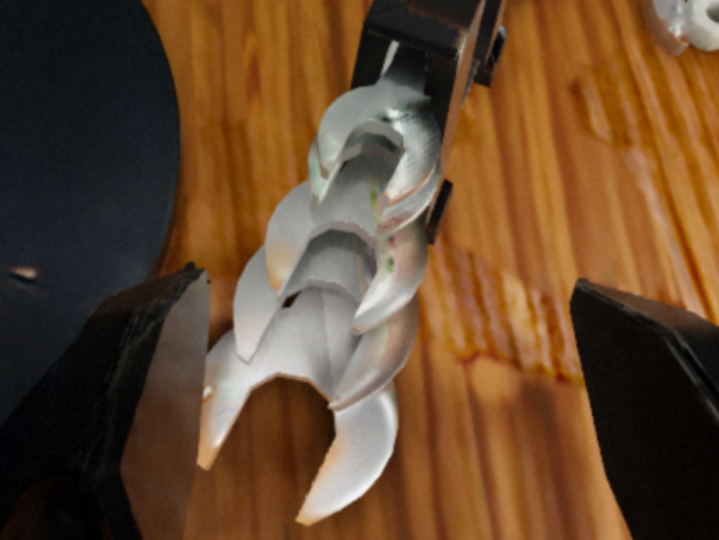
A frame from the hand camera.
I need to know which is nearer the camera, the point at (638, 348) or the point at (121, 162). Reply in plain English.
Of the point at (638, 348) and the point at (121, 162), the camera is closer to the point at (638, 348).
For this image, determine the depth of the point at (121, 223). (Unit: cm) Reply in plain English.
The depth of the point at (121, 223) is 14.4 cm.
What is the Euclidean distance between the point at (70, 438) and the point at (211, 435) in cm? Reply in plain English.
Straight-line distance, the point at (70, 438) to the point at (211, 435): 7.2 cm.
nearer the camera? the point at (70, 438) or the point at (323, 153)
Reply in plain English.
The point at (70, 438) and the point at (323, 153) differ in depth, and the closer of them is the point at (70, 438).
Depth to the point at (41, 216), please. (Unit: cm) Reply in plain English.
The point at (41, 216) lies at roughly 14.1 cm from the camera.
